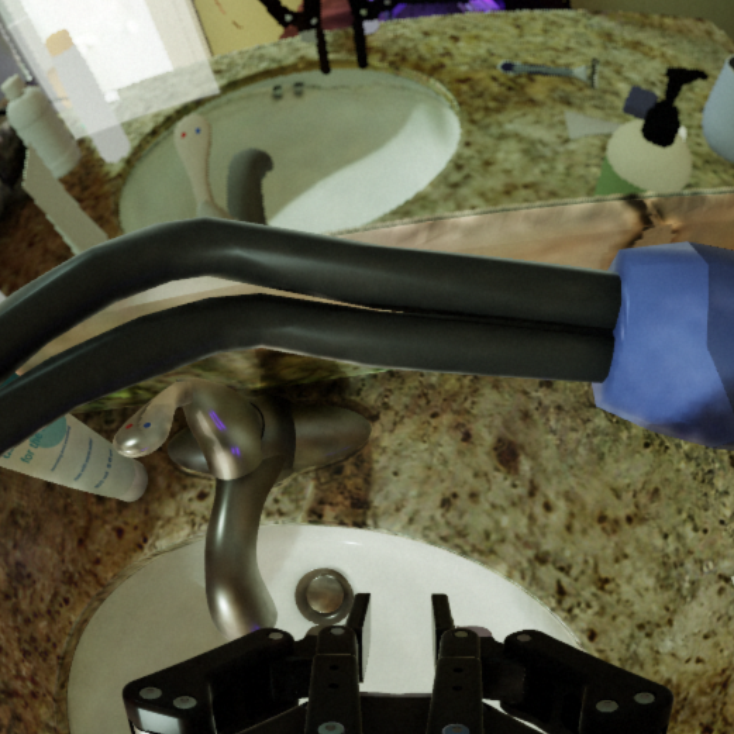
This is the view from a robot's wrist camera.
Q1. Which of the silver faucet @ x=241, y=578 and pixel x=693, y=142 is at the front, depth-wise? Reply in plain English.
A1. I'd say pixel x=693, y=142.

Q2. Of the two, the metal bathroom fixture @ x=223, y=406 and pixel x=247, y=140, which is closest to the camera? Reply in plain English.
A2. The nearer one is pixel x=247, y=140.

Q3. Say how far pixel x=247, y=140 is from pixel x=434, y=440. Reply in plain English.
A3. Somewhere around 23.7 centimeters.

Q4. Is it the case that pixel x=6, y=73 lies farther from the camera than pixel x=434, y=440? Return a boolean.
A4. false

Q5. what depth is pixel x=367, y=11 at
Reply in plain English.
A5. It's 14.6 centimeters away.

